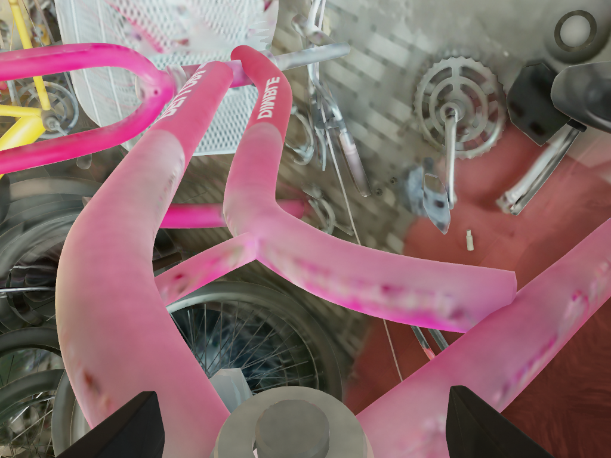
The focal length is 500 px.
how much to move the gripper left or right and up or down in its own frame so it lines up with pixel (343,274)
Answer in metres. 0.016m right / 0.028m down
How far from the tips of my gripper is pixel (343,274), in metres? 0.112m
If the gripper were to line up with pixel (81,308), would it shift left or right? left
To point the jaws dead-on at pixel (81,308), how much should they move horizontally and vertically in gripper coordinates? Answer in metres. 0.084m left / 0.025m down
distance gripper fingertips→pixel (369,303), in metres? 0.107m
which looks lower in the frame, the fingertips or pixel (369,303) the fingertips
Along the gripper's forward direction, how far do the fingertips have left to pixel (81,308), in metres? 0.076m
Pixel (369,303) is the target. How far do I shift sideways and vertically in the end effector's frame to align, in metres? 0.026m right / 0.037m down
